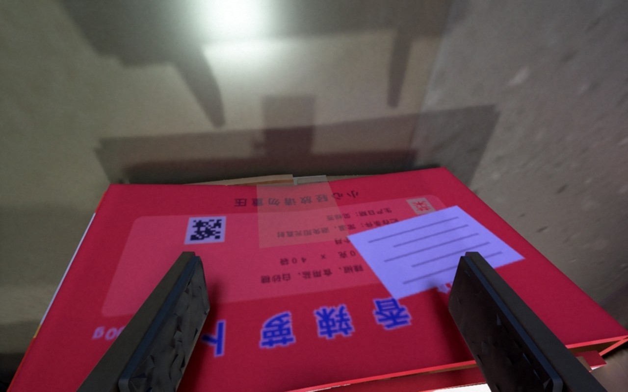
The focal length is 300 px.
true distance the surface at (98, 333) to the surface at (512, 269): 6.8 in
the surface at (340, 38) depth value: 5.6 in
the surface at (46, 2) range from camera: 4.6 in
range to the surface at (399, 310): 4.8 in
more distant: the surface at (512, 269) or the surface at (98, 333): the surface at (512, 269)
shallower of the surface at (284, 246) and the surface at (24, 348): the surface at (284, 246)
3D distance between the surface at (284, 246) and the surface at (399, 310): 2.4 in
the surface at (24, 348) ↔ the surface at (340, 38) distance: 15.8 in
